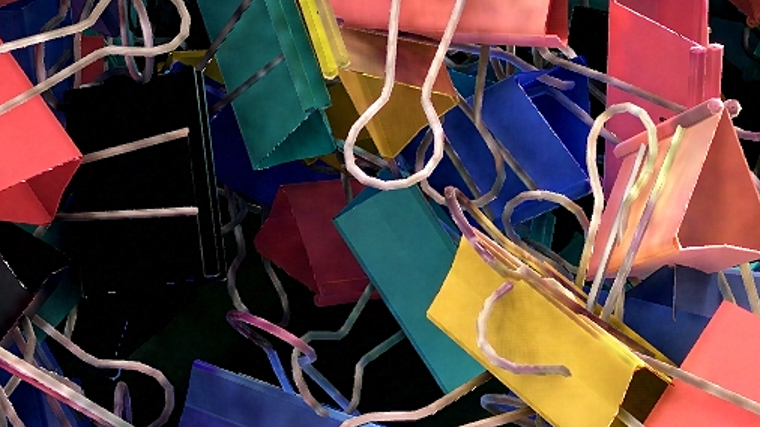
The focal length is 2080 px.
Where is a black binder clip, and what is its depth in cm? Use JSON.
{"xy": [149, 247], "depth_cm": 38.8}
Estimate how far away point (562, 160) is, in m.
0.39
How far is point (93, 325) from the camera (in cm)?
41.0
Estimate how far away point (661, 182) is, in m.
0.35
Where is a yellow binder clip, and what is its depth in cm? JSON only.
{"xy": [609, 373], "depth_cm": 32.6}
